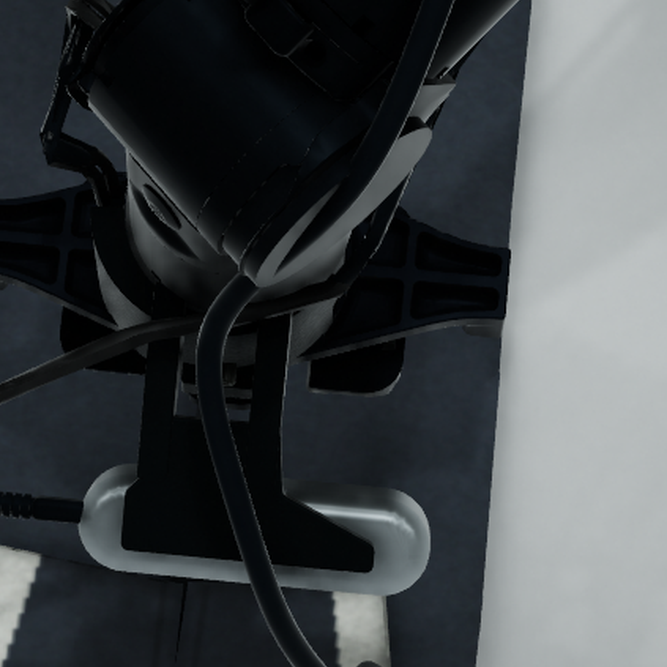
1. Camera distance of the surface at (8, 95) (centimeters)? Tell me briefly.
116.2 cm.
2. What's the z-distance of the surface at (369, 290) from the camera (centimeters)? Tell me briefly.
102.7 cm.
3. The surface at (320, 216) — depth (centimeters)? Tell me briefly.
86.5 cm, roughly.
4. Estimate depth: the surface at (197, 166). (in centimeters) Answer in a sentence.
That's 86.5 cm.
